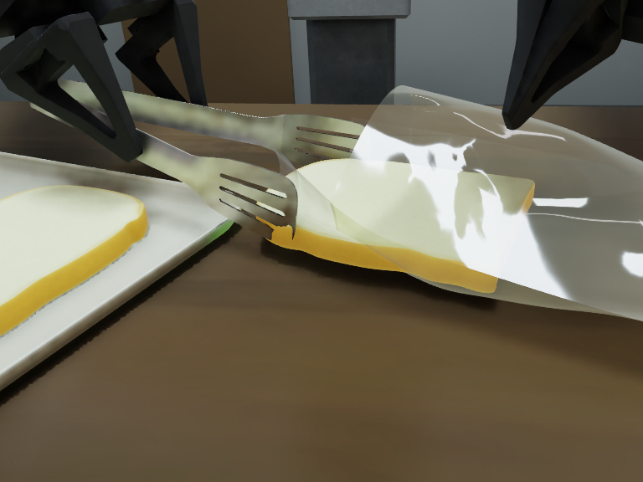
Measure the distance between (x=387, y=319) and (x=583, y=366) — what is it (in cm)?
8.4

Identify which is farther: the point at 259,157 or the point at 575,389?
the point at 259,157

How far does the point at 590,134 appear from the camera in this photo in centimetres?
49.2

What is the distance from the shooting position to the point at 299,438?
208 mm

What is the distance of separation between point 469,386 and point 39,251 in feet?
0.721

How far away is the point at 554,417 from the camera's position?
0.209 meters

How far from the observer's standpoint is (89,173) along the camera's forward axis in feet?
1.418

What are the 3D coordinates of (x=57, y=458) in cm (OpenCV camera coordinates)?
(-8.9, 7.4, 20.7)

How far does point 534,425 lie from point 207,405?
0.119m

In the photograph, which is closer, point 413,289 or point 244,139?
point 413,289

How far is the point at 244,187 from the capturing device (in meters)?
0.309

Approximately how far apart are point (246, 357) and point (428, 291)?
94 millimetres

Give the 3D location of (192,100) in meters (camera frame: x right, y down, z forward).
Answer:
(-0.085, -0.093, 0.399)

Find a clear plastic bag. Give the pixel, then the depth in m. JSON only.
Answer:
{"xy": [491, 183], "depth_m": 0.259}

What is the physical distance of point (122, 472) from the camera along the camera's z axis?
0.656ft

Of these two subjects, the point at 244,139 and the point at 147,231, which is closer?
the point at 147,231

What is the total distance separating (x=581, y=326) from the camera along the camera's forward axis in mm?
256

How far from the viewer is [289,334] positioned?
10.35 inches
